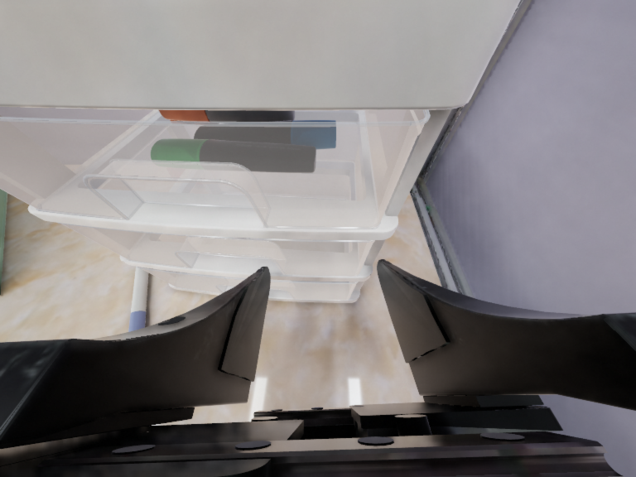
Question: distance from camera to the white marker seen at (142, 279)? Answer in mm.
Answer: ~229 mm

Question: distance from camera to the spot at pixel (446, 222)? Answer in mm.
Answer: ~339 mm

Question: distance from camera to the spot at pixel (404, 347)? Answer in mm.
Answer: ~108 mm

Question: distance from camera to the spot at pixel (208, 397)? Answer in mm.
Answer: ~69 mm

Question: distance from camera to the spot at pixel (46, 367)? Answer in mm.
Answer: ~31 mm

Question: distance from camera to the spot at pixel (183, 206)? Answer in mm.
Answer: ~116 mm

